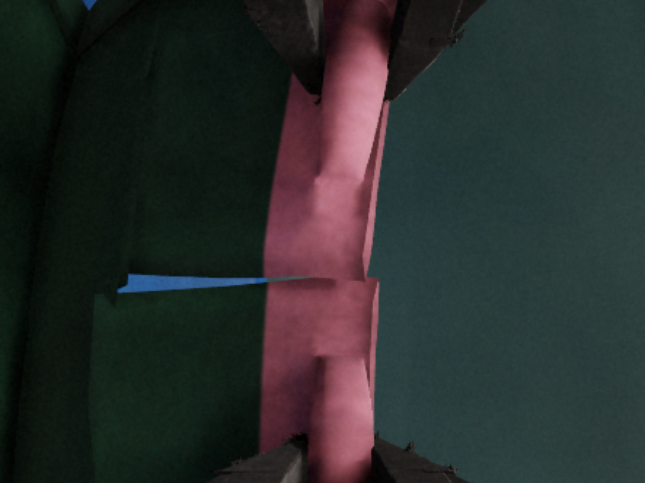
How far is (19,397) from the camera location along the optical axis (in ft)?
0.807

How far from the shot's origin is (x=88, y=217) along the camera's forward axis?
224 millimetres

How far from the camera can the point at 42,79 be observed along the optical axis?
265mm

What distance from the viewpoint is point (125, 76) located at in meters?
0.226

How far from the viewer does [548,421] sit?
0.579 m

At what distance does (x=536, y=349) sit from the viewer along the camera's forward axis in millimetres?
595

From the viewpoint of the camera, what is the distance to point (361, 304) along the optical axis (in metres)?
0.166
